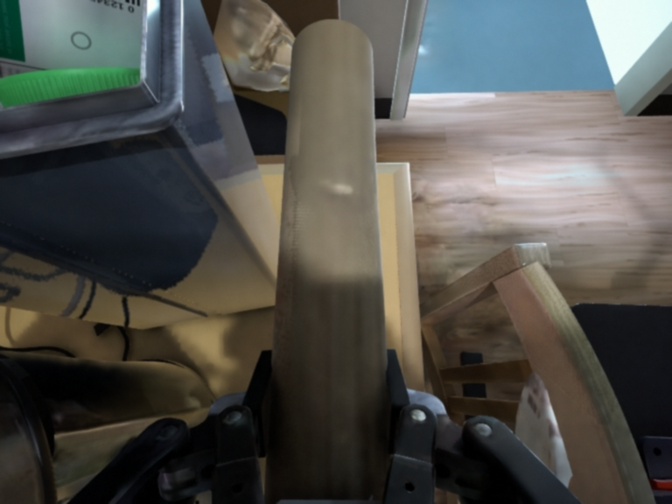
Please verify whether the lens is less than 28 cm from the brown cardboard tube at [325, 252].
a: Yes
b: No
a
Taking depth into account, what's the distance between the point at [497, 490] and the brown cardboard tube at [325, 252]?
a: 10 cm
b: 15 cm
a
Tell me whether the point at [126, 237] is closer to the camera than the point at [104, 51].
a: No
b: Yes
a
Quick one: depth of the point at [97, 427]?
a: 21 cm
b: 15 cm
a
How far into the scene is the point at [75, 467], counting from the camera?
a: 56 cm
b: 20 cm
c: 33 cm
d: 94 cm
b
Depth reading at the point at [497, 490]?
a: 17 cm
b: 11 cm
c: 8 cm
d: 5 cm
b
What's the depth to the point at [304, 494]?
a: 12 cm
b: 25 cm
c: 2 cm
d: 5 cm
a
How far back from the lens is the point at [112, 355]?
a: 8 cm
b: 24 cm
c: 14 cm
d: 43 cm
d
